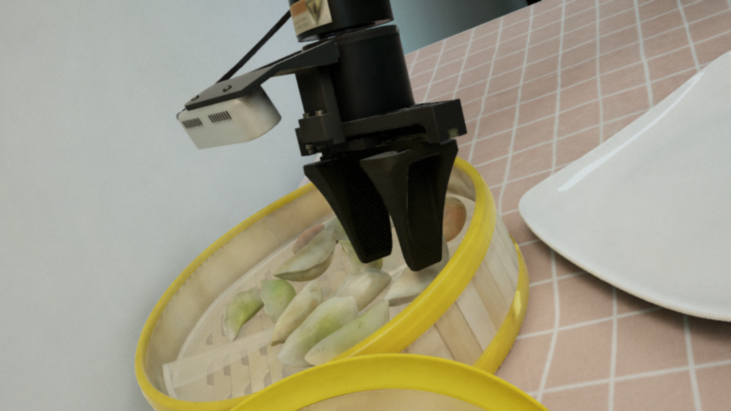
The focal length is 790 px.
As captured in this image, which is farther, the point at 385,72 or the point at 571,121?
the point at 571,121

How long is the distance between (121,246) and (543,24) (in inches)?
21.54

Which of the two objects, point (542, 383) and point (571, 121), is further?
point (571, 121)

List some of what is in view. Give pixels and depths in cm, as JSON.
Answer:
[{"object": "pale dumpling", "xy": [323, 252], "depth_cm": 56.6}, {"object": "green dumpling", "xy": [248, 307], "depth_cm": 55.9}]

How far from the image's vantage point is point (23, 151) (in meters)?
0.528

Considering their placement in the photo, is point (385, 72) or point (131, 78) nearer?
point (385, 72)

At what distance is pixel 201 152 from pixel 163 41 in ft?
0.338

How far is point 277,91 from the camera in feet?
2.774

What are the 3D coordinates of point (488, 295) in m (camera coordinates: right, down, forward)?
(0.070, 0.051, 0.444)

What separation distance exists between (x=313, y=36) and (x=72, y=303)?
0.246 metres

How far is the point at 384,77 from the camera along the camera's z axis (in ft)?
1.433

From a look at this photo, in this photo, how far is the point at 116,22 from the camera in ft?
2.119

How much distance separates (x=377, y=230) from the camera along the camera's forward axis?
495 mm

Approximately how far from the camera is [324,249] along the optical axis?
56.9cm

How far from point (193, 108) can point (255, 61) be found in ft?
1.257

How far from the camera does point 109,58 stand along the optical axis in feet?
2.059

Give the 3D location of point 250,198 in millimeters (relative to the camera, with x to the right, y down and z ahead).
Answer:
(-109, -7, 748)

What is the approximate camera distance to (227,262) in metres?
0.618
